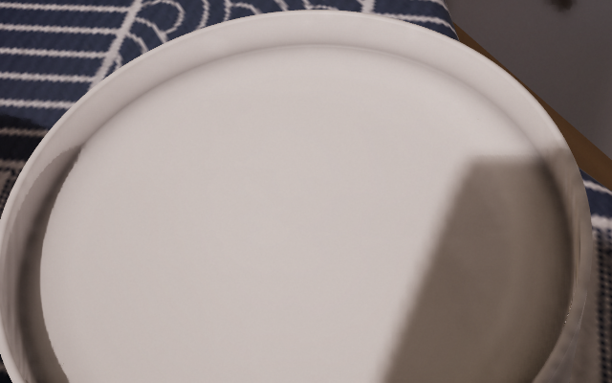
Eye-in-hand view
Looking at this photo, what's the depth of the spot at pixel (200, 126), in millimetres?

80 mm or so.

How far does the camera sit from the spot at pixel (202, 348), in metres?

Maybe 0.064 m.

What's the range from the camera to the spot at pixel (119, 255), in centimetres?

Around 7.1 cm.

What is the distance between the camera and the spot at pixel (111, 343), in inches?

It's about 2.6 in away.

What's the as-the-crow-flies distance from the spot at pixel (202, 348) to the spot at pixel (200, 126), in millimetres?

Roughly 26 mm in a straight line.

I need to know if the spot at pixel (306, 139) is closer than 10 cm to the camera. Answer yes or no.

Yes.

